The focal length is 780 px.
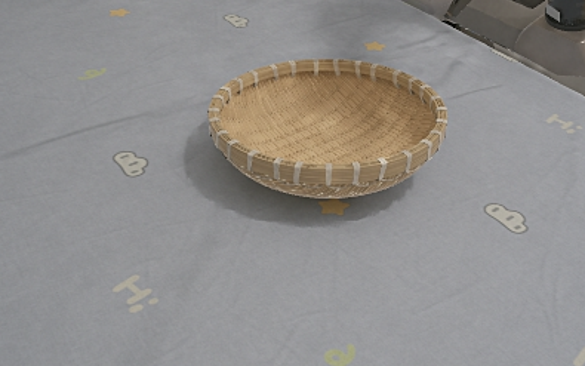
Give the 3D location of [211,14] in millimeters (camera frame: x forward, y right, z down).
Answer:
(1315, -139, -289)

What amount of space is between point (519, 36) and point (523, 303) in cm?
63.1

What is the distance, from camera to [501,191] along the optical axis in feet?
3.019

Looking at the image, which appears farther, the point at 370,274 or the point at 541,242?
the point at 541,242

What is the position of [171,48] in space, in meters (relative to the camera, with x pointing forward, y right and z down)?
(1.197, -0.189, -0.210)

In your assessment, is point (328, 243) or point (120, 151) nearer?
point (328, 243)

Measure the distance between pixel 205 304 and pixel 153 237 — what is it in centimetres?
11.5

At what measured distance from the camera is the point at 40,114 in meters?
1.014

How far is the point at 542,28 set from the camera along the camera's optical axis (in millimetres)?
1203

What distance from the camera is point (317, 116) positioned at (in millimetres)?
1027

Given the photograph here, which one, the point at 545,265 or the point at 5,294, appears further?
the point at 545,265

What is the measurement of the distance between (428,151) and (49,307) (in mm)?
418

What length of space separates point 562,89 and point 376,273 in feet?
1.740

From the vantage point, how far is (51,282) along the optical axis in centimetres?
75.9

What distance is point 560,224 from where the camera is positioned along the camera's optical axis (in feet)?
2.866

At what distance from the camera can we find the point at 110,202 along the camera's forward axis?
2.846 ft

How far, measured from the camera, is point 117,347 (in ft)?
2.282
